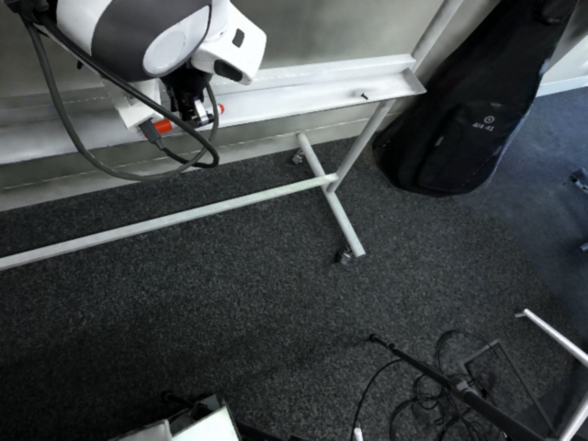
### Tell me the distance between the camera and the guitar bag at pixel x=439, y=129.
Somewhere near 1209 mm.

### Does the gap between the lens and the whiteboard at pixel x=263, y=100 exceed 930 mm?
no

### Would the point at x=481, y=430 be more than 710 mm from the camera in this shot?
yes

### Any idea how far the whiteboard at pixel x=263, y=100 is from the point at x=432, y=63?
~992 mm

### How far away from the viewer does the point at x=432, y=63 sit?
That's 1293 mm.

